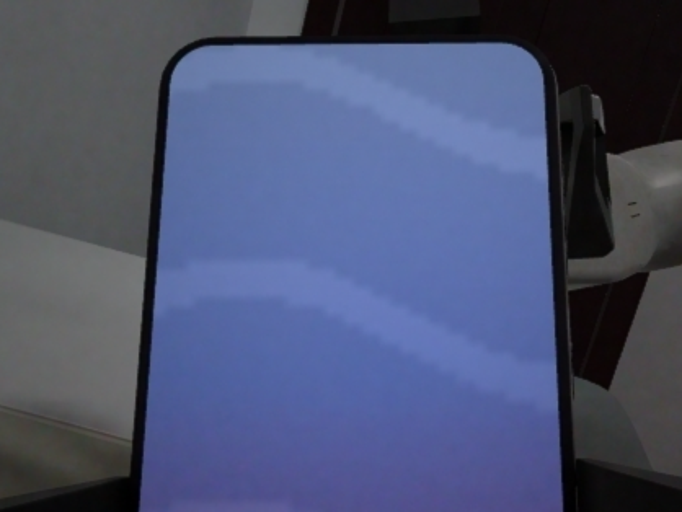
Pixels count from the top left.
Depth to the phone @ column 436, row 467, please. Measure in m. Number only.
0.099
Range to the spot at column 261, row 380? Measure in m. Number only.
0.105
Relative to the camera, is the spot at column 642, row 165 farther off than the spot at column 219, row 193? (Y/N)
Y
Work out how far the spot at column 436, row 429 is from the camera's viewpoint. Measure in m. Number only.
0.100
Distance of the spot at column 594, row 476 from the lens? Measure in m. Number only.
0.089
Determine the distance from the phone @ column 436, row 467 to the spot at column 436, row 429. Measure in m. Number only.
0.006
